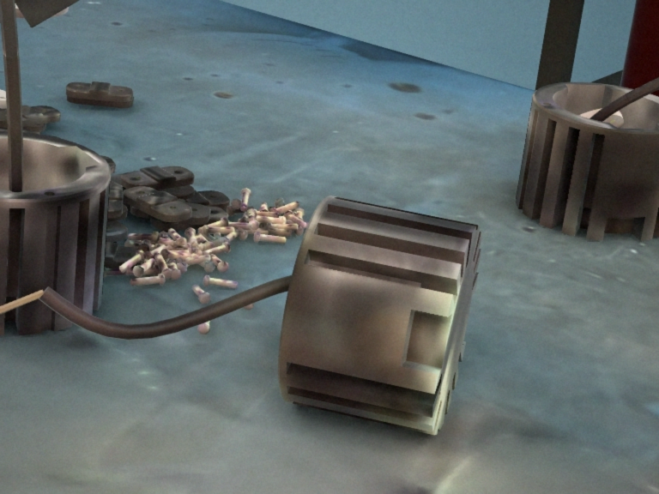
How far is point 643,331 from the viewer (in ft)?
1.560

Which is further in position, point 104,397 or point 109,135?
point 109,135

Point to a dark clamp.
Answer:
(164, 212)

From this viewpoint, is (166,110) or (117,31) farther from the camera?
(117,31)

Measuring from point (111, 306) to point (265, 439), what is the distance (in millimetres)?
77

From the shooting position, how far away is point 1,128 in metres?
0.569

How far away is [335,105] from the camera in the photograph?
63.7 centimetres

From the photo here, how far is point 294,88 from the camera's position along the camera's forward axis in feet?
2.133

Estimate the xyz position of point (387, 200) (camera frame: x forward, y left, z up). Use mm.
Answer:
(549, -19, 15)

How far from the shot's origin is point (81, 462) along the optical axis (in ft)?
1.231

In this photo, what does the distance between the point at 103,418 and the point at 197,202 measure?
13.5 centimetres

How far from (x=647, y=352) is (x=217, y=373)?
0.121 metres

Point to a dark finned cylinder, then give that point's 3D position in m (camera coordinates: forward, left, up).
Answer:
(396, 353), at (0.379, -0.015, -0.024)

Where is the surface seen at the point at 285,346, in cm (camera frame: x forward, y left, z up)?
(38.5, 1.0, -2.2)

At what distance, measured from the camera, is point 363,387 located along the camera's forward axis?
38.7 cm

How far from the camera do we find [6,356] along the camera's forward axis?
41.8 cm

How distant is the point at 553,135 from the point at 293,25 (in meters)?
0.225

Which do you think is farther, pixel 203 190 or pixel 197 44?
pixel 197 44

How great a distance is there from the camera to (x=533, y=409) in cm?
42.4
